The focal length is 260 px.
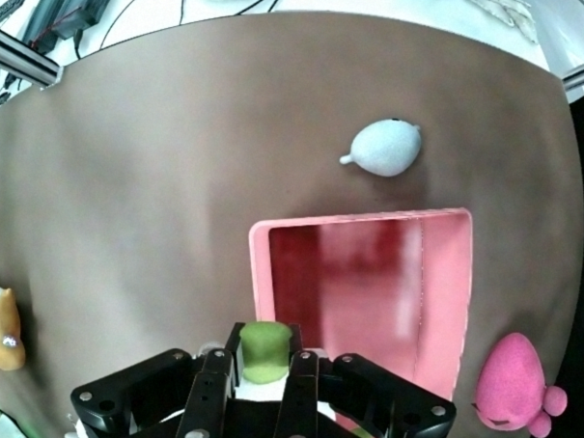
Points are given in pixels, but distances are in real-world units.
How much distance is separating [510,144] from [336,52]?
350mm

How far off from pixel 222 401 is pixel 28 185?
56.4 centimetres

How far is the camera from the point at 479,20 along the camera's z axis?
36.0cm

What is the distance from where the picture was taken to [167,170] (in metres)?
0.333

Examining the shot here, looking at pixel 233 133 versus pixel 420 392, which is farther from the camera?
pixel 233 133

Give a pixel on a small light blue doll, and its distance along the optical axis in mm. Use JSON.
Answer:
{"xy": [382, 144], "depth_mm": 280}

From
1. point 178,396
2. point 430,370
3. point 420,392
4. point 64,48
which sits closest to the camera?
point 420,392

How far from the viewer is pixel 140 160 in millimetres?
332

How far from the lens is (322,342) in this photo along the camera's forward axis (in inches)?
13.35

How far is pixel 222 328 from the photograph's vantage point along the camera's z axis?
0.337 metres

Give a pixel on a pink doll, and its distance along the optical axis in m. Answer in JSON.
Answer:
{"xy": [516, 380], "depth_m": 0.248}

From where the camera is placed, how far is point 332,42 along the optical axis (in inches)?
13.41

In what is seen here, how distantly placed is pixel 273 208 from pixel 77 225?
325 mm

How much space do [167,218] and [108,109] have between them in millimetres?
219

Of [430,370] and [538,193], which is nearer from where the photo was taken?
[430,370]

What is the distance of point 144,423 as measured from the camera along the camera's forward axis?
70 mm

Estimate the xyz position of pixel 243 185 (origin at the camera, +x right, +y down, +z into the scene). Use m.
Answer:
(-0.063, -0.044, 0.337)

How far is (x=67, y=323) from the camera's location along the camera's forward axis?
0.326m

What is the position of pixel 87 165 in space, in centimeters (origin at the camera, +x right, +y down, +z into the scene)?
(-32.8, -9.1, 32.8)
